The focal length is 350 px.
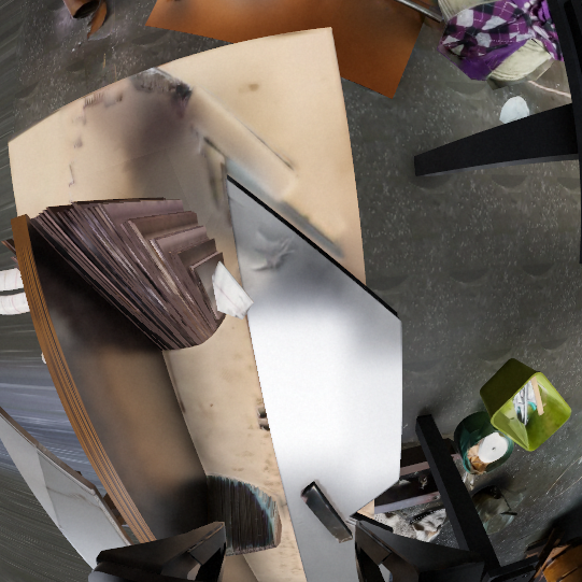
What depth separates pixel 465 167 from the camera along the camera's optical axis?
41.5cm

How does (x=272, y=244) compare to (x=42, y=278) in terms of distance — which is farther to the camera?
(x=272, y=244)

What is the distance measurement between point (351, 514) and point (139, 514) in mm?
181

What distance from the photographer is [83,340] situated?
5.70 inches

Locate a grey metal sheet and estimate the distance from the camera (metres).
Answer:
(349, 381), 0.214 metres

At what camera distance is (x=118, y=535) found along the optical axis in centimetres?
23.4

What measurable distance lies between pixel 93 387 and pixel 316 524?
22.6 centimetres

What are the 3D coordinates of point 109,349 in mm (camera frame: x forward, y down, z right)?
(165, 31, -97)

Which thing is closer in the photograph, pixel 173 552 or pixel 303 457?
pixel 173 552

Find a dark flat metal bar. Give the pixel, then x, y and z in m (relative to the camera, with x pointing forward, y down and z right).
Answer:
[340, 528], at (0.246, 0.204, 0.042)

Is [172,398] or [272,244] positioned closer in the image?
[272,244]

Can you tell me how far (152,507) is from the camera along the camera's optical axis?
0.168m

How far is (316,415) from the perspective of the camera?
0.222 metres

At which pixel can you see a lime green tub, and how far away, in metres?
(514, 412), 0.781 metres

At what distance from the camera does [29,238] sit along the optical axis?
0.379 ft

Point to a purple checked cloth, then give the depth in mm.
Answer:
[516,18], 349 mm

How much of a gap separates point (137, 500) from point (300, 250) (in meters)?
0.172

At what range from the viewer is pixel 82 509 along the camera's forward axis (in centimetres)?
22.9

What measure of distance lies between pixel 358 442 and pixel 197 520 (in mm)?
140

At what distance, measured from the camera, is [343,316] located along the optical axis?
203 millimetres

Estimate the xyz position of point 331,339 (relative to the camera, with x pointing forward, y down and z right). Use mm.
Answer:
(207, 29, 25)
